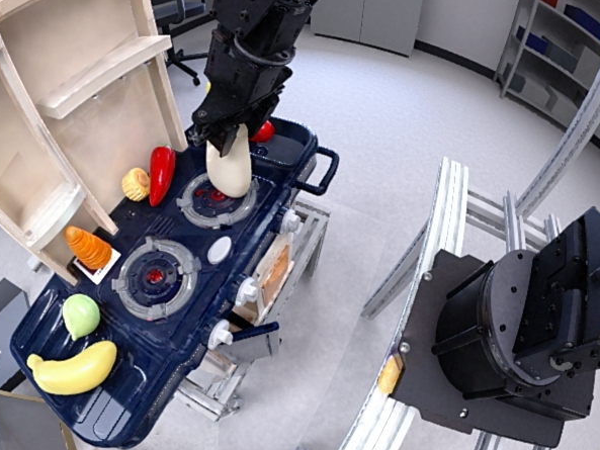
Operator: need distance the orange carrot at 76,240 to the yellow banana at 102,353
No need to be exact.
Robot: approx. 11 cm
Operator: Measure how far the light green pear at 75,311 and the spot at 309,447 are from each other. No need to be exact.
Robot: approx. 65 cm
Operator: The open door at 266,334 — depth? No need to be exact.
Robot: approx. 27 cm
Operator: How far back from the lens is the light green pear at 75,311? No need to be exact.
Robot: approx. 17 cm
